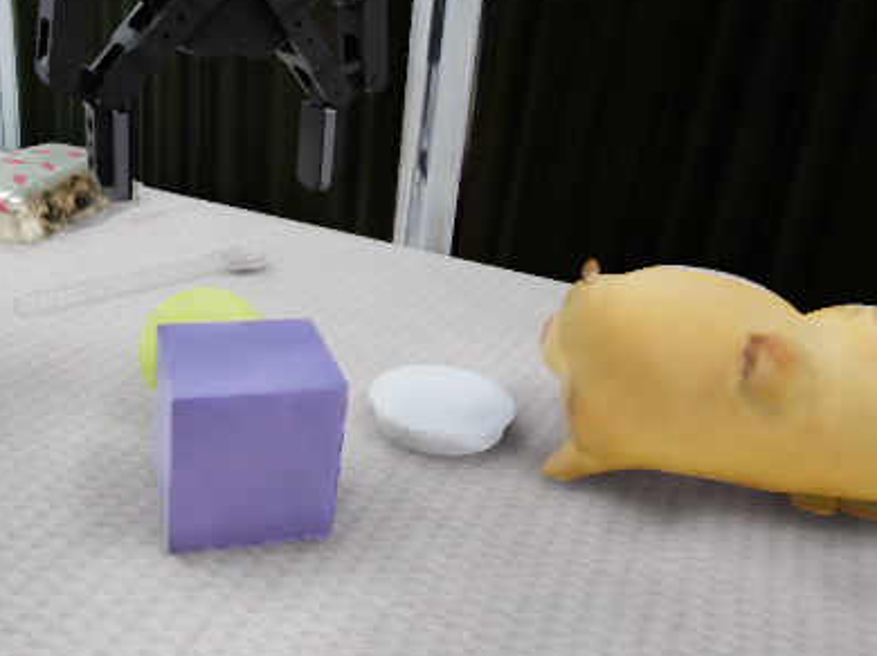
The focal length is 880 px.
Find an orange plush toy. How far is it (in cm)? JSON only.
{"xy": [722, 374], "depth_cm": 38.0}
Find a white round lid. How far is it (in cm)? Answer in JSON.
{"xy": [455, 396], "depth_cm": 46.7}
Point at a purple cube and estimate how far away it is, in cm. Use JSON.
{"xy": [223, 470], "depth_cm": 33.9}
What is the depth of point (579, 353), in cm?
41.5
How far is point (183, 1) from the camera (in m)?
0.34
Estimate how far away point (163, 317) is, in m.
0.42
